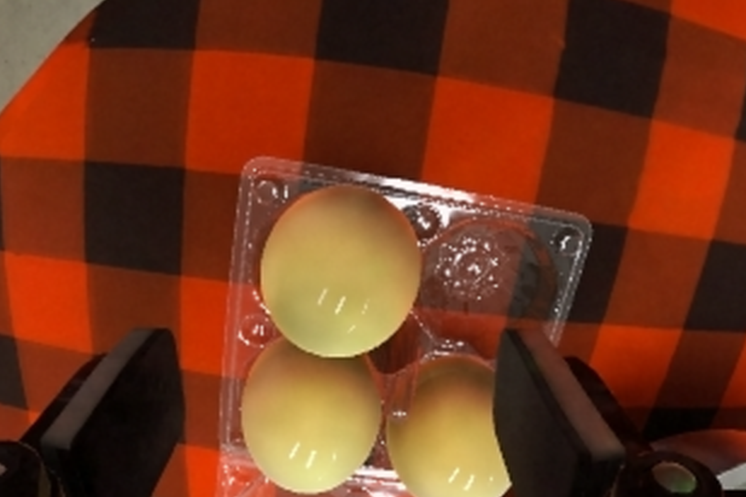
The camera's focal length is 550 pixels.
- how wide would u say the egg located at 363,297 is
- 4.0 cm.
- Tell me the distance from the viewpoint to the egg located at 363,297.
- 12.2 cm.
